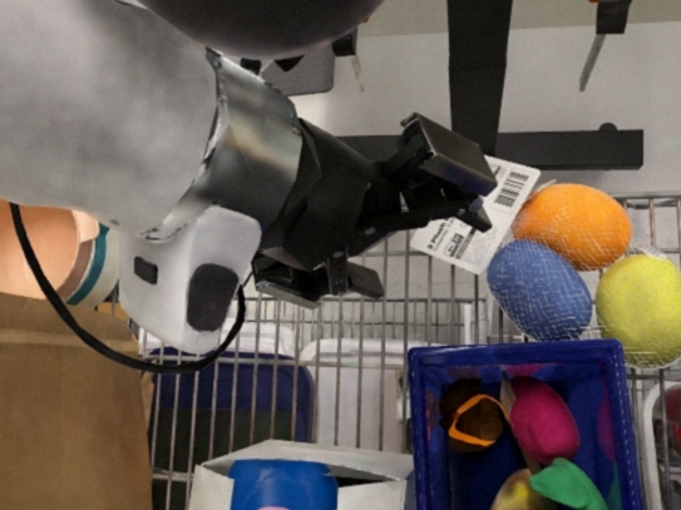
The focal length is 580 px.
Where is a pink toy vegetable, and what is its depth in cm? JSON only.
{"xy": [539, 407], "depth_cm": 38.9}
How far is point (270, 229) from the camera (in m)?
0.271
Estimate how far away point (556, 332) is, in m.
0.437
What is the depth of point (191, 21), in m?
0.136
